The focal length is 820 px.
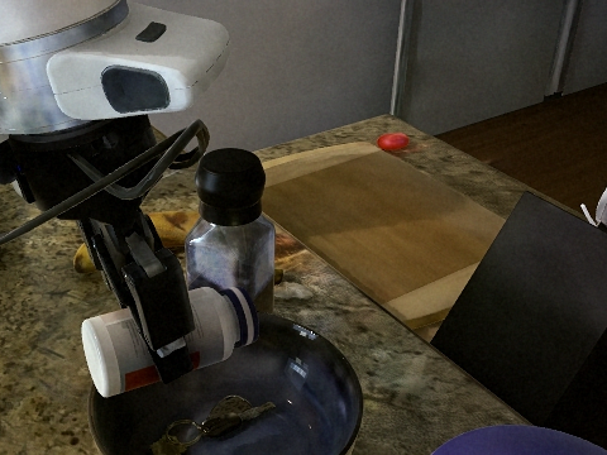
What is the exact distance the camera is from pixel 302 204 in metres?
1.062

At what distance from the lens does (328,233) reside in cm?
100.4

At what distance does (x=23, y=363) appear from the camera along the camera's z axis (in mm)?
661

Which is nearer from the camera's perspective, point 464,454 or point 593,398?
point 464,454

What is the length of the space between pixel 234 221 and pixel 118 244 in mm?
178

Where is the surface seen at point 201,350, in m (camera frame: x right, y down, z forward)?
(-0.063, 0.076, 0.507)

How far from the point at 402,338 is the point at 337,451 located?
174mm

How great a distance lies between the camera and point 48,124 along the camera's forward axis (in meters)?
0.388

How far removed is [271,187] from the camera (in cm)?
109.6

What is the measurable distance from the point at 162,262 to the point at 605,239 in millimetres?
404

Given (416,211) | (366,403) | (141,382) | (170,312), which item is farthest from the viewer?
(416,211)

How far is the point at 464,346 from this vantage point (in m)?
0.728

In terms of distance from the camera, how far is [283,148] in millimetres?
1271

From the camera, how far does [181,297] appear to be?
43.5cm

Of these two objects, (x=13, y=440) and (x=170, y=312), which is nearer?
(x=170, y=312)

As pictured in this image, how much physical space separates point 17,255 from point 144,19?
1.495 feet

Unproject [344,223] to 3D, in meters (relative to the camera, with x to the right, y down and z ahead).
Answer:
(0.051, -0.006, 1.026)

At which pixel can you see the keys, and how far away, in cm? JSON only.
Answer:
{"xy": [215, 426], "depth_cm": 58.8}
